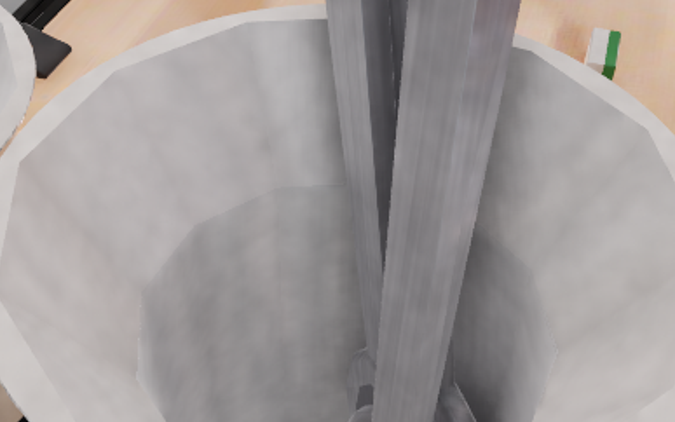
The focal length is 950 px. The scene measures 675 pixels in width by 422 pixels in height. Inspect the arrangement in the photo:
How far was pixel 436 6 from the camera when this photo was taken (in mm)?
100

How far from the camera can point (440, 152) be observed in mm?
106

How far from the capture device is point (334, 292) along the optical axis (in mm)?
151

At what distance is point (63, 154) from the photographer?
4.41 inches

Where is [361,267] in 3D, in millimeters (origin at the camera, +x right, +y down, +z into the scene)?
(4, 8, 139)

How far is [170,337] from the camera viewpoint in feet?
0.432

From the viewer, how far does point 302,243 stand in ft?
0.468

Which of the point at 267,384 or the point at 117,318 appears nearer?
the point at 117,318

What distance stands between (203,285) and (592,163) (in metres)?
0.057

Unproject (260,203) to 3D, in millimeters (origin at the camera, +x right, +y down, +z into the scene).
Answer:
(-11, -1, 134)

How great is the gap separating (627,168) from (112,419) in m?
0.066

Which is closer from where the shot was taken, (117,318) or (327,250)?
(117,318)

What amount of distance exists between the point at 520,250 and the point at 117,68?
0.187 ft

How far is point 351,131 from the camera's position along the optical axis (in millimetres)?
126

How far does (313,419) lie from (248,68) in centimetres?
7.4

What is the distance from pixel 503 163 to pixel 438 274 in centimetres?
2.1

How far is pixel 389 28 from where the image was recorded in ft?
0.377

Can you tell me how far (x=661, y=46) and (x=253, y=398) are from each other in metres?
0.326

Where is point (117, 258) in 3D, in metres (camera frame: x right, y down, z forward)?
(-0.027, 0.006, 0.117)

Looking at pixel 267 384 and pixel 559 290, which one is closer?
pixel 559 290

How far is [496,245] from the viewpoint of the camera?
12.8cm
